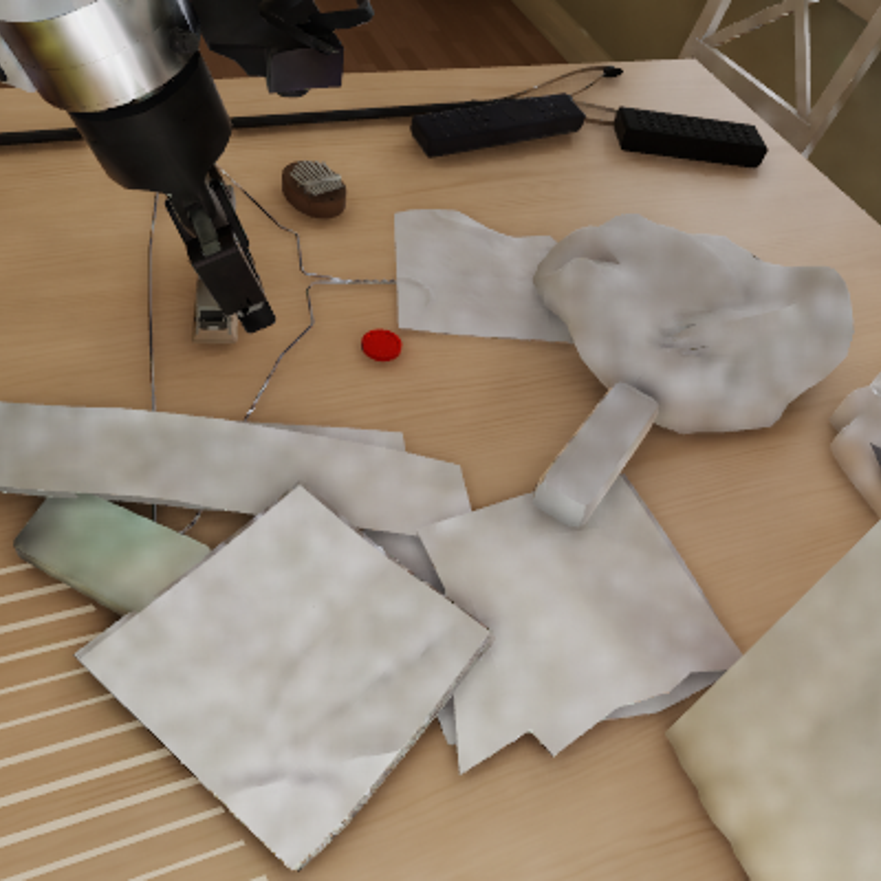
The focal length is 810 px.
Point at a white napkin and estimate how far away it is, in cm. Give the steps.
Position in the image: (639, 633)
Edge pixels: (515, 498), (602, 720)
Size in the image = sqrt((602 - 515)**2 + (720 - 498)**2) = 238 px
Physical size ~ 15.7 cm
Distance = focal length * physical size / size in the image = 810 * 15.7 / 238 = 53.4 cm
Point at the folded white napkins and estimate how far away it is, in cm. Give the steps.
Position in the image: (260, 661)
Edge pixels: (185, 765), (390, 555)
Size in the image = sqrt((390 - 185)**2 + (765 - 555)**2) = 293 px
Physical size ~ 16.2 cm
Distance = focal length * physical size / size in the image = 810 * 16.2 / 293 = 44.8 cm
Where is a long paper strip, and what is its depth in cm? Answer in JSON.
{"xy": [34, 448], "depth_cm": 50.4}
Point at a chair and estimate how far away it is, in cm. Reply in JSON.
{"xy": [703, 42], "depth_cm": 162.0}
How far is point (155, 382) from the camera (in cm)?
58.9
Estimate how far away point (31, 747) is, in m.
0.420
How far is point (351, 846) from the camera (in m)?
0.412
